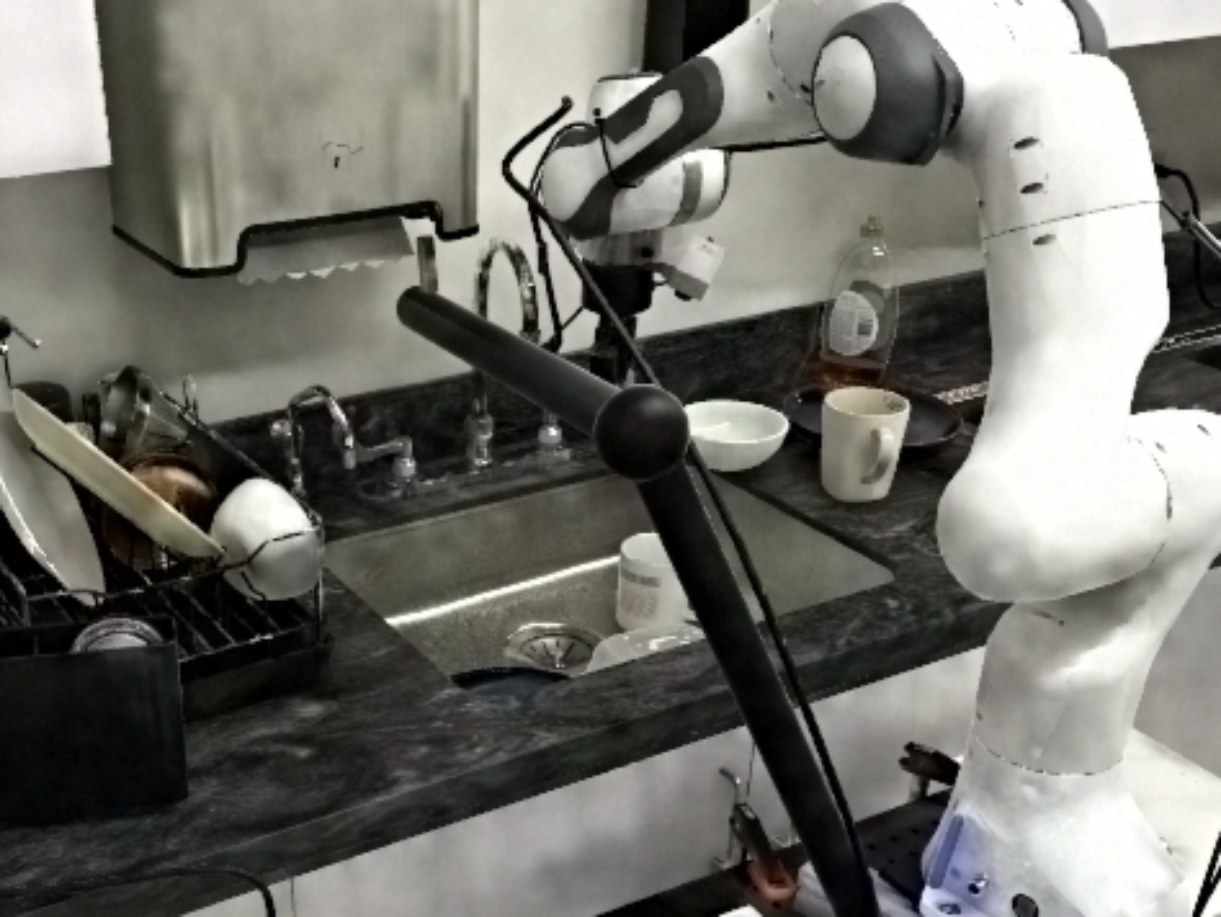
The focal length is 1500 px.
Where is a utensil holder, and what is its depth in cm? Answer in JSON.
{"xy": [122, 753], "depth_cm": 117.4}
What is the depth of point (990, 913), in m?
1.163
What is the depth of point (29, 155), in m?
1.151
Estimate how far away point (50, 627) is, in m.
1.159
